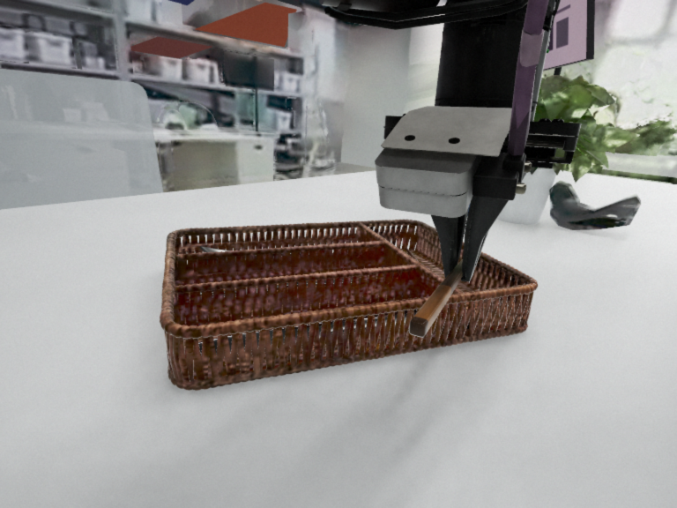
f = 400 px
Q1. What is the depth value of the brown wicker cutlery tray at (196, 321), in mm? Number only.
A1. 348

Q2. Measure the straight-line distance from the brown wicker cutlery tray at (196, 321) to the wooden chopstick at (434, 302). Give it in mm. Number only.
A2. 226

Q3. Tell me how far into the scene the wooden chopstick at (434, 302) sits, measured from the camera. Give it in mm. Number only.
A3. 207

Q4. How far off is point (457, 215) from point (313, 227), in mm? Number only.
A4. 357

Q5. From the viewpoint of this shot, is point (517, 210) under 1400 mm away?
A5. Yes.

